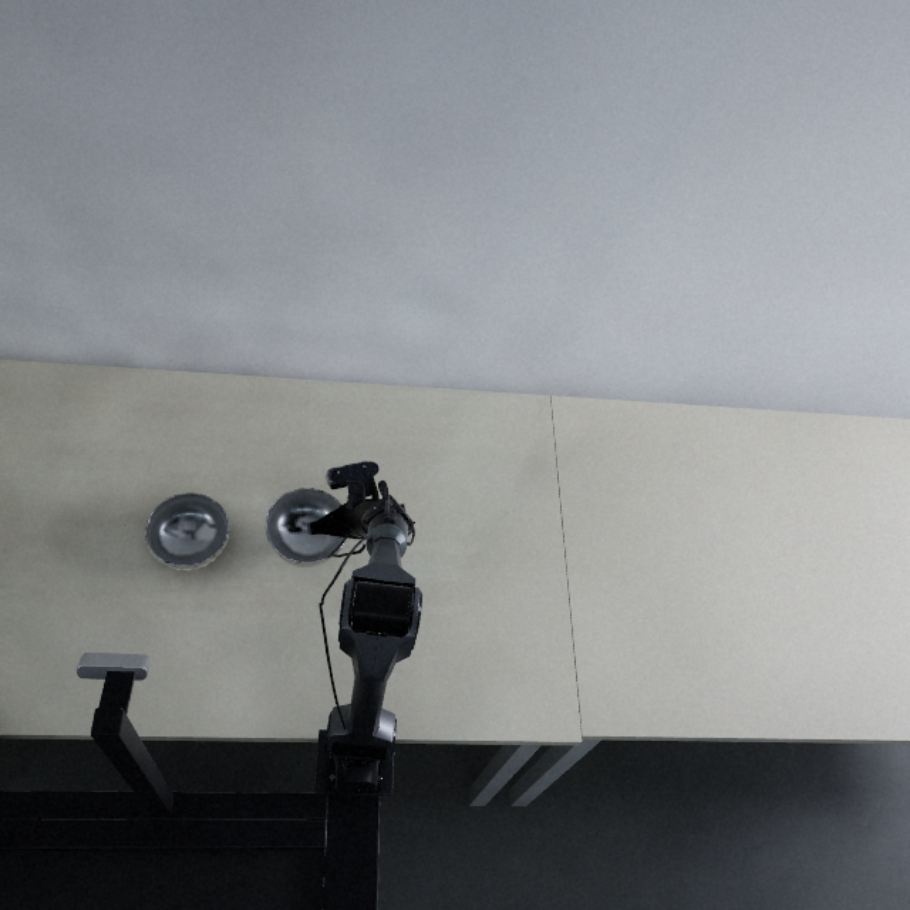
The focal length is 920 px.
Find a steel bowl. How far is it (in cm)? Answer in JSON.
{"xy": [194, 523], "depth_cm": 161.3}
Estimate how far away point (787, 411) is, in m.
1.958
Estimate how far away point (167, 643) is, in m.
1.513
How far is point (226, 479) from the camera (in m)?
1.682
